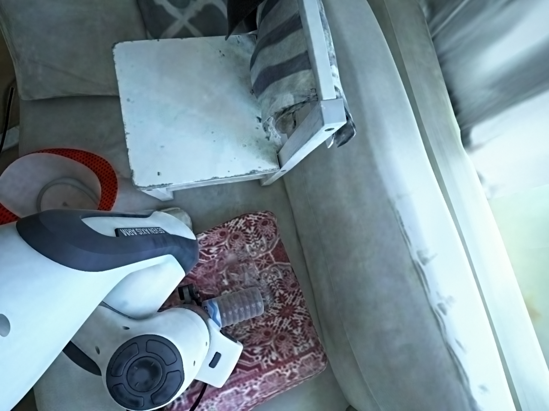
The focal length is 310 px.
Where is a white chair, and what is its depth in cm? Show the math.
Location: (194, 132)
Opposite edges: (212, 36), (246, 180)
Apparent span = √((246 - 212)² + (180 - 36)²) = 148 px
Actual span ≈ 27.6 cm
Distance = focal length · actual span / apparent span = 310 · 27.6 / 148 = 57.8 cm
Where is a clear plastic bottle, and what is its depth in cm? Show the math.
Location: (248, 303)
Opposite edges: (229, 293), (238, 321)
Apparent span = √((238 - 229)² + (321 - 293)²) = 29 px
Actual span ≈ 6.0 cm
Distance = focal length · actual span / apparent span = 310 · 6.0 / 29 = 64.1 cm
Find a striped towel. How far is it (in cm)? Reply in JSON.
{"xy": [281, 23], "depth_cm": 38.4}
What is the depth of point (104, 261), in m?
0.20
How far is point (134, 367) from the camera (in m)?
0.29
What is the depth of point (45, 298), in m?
0.17
